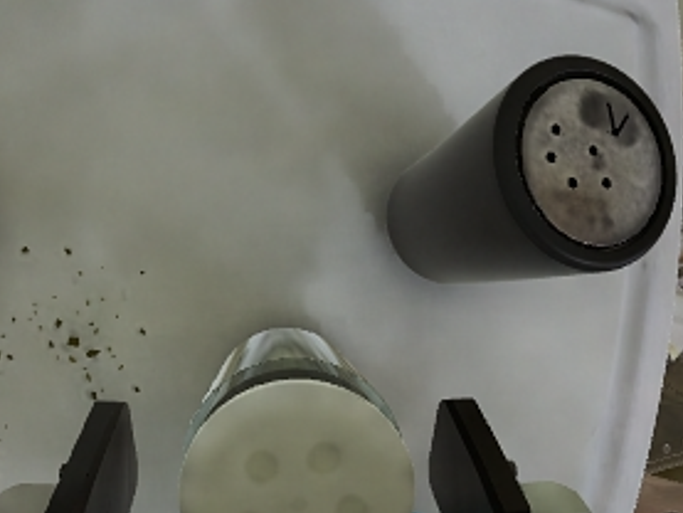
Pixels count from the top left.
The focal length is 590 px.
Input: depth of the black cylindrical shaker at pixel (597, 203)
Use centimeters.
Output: About 9.4 cm
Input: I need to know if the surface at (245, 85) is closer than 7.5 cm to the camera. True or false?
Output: False
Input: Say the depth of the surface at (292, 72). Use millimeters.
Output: About 182 mm
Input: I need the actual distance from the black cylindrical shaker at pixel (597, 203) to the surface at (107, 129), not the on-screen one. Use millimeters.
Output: About 146 mm
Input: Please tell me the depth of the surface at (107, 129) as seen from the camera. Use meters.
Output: About 0.175 m
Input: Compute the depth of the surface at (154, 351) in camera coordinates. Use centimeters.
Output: About 17.3 cm
